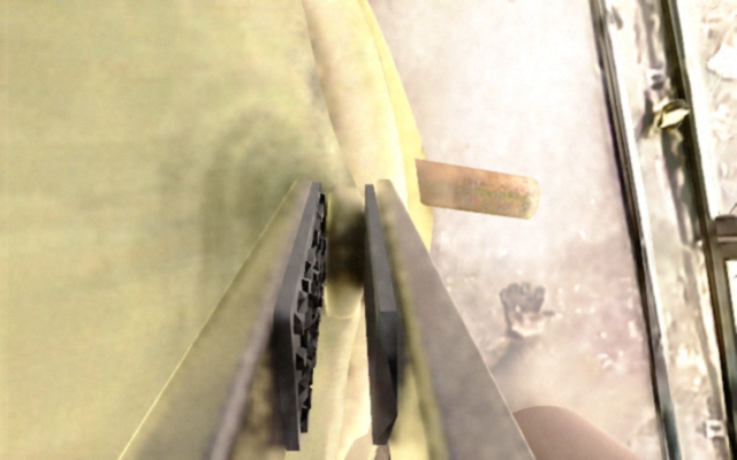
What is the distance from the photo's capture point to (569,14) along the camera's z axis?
1055 mm

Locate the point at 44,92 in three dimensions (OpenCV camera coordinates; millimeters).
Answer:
(-66, -28, 74)

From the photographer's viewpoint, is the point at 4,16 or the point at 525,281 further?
the point at 525,281

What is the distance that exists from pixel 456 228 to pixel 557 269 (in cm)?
30.6

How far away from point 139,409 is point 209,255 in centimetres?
3.9

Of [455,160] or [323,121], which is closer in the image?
[323,121]

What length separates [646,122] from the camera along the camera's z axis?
1.055 meters

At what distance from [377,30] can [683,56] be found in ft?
4.271

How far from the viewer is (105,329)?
0.082 meters

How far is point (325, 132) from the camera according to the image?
10.6cm

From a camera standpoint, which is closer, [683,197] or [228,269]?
[228,269]

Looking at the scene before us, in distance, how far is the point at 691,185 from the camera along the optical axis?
3.462ft

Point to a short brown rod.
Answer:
(522, 191)

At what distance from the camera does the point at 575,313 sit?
3.350 ft

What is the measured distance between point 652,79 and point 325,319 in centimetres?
135.1

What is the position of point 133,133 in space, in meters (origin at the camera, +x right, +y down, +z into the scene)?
(-0.053, -0.022, 0.083)

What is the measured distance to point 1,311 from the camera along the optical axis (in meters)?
0.072

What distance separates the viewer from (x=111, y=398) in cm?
8.3
